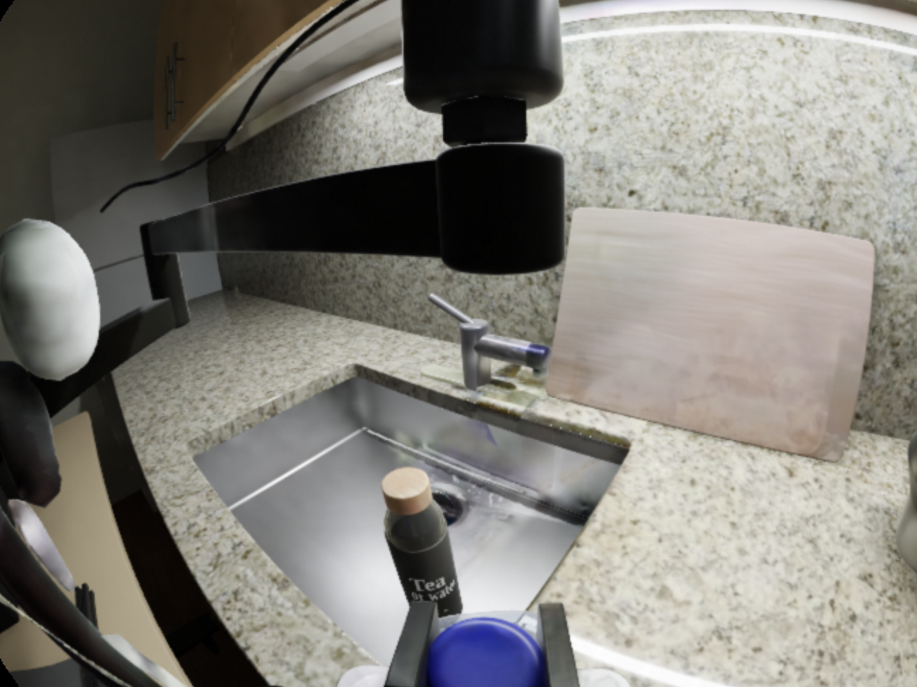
Along the approach axis, how far is the dark grey bottle at [412, 553] ahead of the jaws?
=> ~25.6 centimetres
left or right of the gripper, the dark grey bottle at [412, 553]?
=> Left
